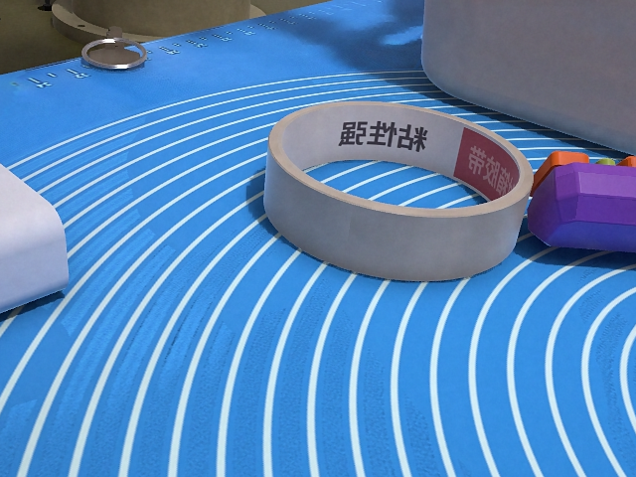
Input: Straight-line distance, the spot at pixel <614, 195> to the tape roll at <293, 147>?
Output: I'd say 105 millimetres.
Input: Which one is more in the foreground, the key at <106, 59> or the spot at pixel <334, 115>?
Output: The spot at pixel <334, 115> sits closer.
Input: I want to know how far the tape roll at <293, 147> is from the camera.
Output: Estimated at 256 millimetres.
Input: From the viewpoint of this shot, is the spot at pixel <559, 173> under 90 millimetres away? (Y/N)
Output: N
